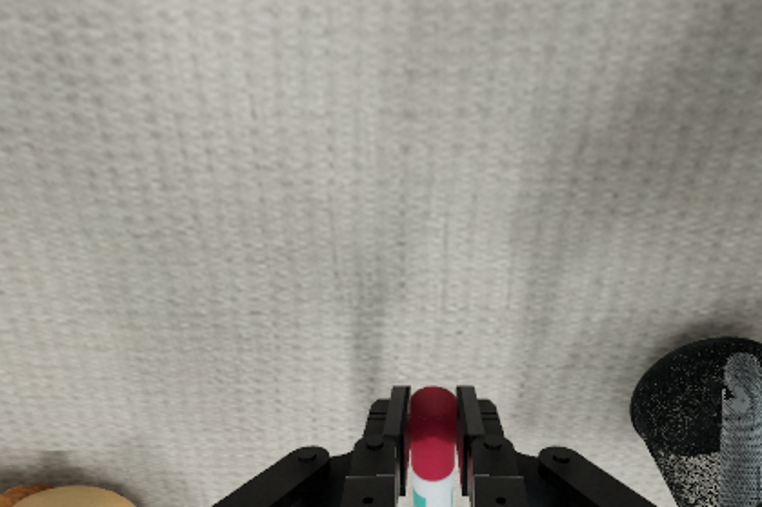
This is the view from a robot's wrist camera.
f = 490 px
**distance from camera to the black mesh pen cup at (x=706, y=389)? Say it as you would aloud.**
nine inches

**With a tolerance of 2 inches, is the gripper pointed at the black mesh pen cup?**
no

